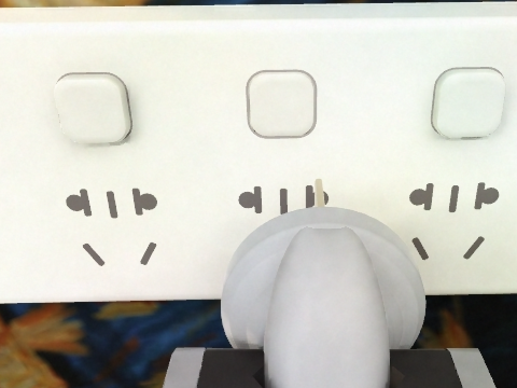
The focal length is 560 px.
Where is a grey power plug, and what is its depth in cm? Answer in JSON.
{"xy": [309, 300], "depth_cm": 8.2}
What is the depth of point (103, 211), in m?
0.14
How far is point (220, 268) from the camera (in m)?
0.15
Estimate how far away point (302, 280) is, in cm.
8.3
